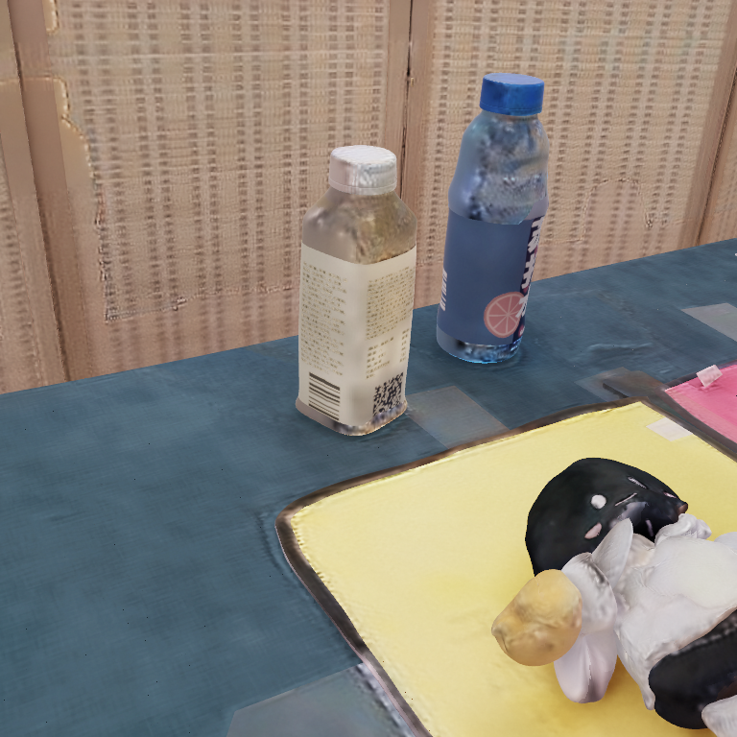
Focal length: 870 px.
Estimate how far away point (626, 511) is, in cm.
39.1
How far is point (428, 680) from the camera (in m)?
0.392
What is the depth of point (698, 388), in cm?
63.4
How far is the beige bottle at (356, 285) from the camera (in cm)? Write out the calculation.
Real size: about 15.4 cm
Endpoints: (349, 434), (361, 194)
Size in pixels = sqrt((361 - 349)^2 + (434 - 194)^2) = 240 px
Distance from the camera = focal length * real size / size in pixels = 870 * 15.4 / 240 = 55.8 cm
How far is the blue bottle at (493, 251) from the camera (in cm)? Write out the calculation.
Real size: about 17.8 cm
Endpoints: (483, 362), (506, 115)
Size in pixels = sqrt((506 - 483)^2 + (362 - 115)^2) = 248 px
Distance from the camera = focal length * real size / size in pixels = 870 * 17.8 / 248 = 62.4 cm
